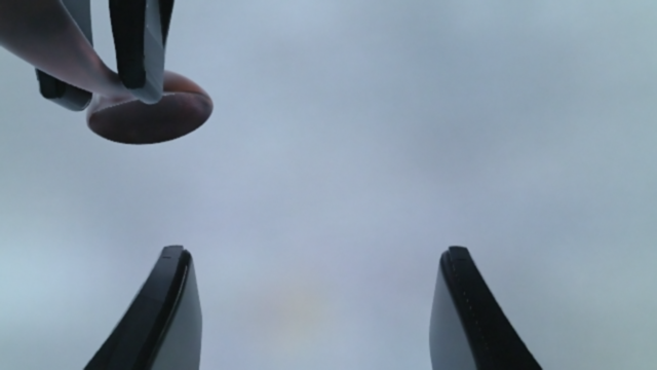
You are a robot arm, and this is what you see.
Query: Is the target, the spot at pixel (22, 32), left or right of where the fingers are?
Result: Left
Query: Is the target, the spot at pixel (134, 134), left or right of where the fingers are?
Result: Left
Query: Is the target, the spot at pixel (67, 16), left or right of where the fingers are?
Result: Left
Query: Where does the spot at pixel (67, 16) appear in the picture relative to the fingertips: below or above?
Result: Above
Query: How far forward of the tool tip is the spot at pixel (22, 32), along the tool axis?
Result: 17 millimetres
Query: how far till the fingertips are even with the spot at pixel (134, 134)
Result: 119 millimetres
